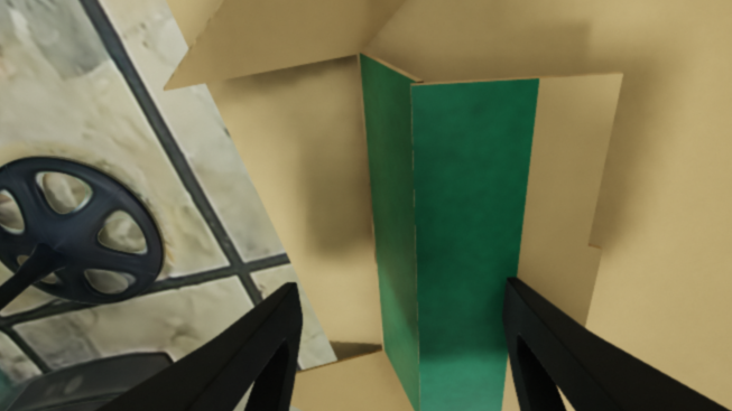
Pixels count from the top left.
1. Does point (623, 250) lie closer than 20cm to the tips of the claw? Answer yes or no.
Yes.
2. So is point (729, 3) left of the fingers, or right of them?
From what I can see, right.
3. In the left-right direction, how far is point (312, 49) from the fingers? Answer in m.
About 0.024m to the left, I think.
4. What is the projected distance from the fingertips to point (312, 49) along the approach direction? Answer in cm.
2.7cm more.
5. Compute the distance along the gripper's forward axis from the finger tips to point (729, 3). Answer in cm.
I'd say 3.2cm.
